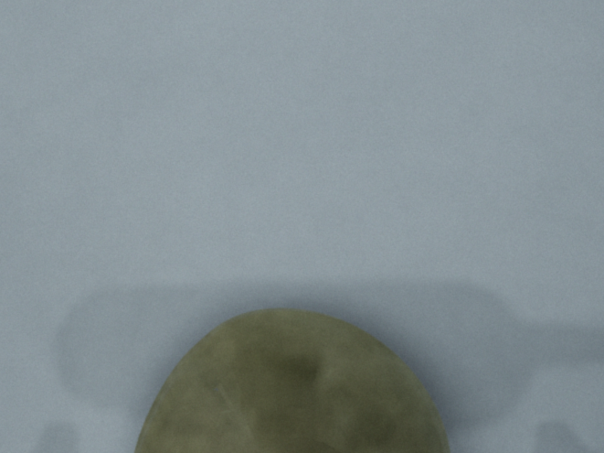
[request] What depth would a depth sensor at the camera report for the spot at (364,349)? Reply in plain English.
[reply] 11.7 cm.
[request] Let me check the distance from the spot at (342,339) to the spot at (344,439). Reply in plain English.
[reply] My estimate is 2.3 cm.
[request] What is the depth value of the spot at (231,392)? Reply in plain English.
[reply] 10.7 cm.
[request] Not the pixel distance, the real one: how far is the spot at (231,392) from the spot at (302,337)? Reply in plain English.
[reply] roughly 1.6 cm
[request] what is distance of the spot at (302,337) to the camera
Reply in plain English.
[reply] Around 11.5 cm.
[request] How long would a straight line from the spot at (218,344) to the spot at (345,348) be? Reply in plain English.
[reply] ~2.4 cm
